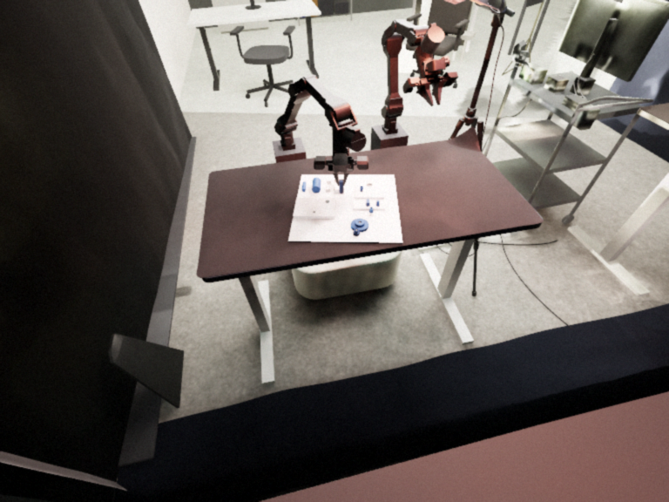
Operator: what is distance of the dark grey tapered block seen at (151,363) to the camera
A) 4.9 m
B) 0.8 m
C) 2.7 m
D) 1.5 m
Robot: D
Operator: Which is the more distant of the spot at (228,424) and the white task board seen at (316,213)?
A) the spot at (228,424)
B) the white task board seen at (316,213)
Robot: A
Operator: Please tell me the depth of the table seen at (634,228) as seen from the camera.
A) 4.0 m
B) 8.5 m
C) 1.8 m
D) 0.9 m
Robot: C
